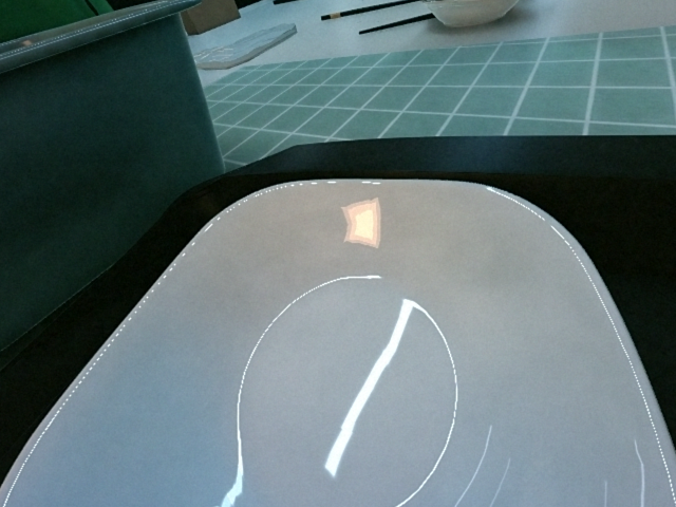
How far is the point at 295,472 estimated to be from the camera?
0.071m

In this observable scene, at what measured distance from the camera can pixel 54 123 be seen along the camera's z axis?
117 millimetres

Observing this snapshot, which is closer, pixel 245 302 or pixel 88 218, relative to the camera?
pixel 245 302

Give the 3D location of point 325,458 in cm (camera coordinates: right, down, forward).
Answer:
(-0.2, 5.4, 7.1)

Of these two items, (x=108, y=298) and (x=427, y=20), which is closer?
(x=108, y=298)

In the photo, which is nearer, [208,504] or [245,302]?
[208,504]

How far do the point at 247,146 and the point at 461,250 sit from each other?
20.2cm

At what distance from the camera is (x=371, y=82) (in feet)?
0.816

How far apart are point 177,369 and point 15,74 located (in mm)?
121

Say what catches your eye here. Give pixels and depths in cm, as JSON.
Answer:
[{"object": "chopstick", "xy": [331, 15], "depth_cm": 49.3}, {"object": "pale blue-grey slab", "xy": [240, 53], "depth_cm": 42.1}]

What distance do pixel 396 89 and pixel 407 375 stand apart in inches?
9.45

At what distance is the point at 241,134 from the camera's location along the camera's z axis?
24.1cm

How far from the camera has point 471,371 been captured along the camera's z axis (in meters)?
0.071

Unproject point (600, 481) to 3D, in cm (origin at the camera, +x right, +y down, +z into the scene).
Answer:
(4.5, 3.8, 4.0)

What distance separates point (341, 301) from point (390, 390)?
0.112 ft

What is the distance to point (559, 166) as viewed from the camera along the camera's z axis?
77 mm

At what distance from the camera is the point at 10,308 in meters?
0.135

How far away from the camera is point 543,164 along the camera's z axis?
0.079 m
